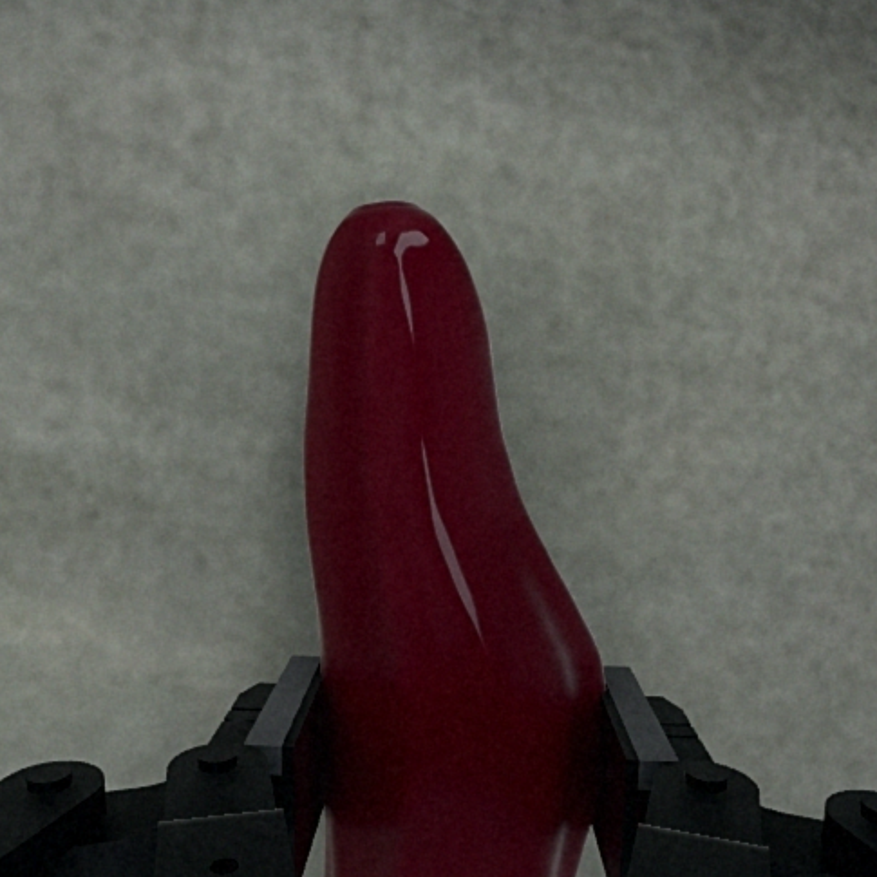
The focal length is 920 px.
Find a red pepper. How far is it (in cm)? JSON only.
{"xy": [469, 778], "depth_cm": 12.6}
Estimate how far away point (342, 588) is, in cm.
13.4
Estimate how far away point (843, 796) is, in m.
0.106
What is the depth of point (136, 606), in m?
0.177
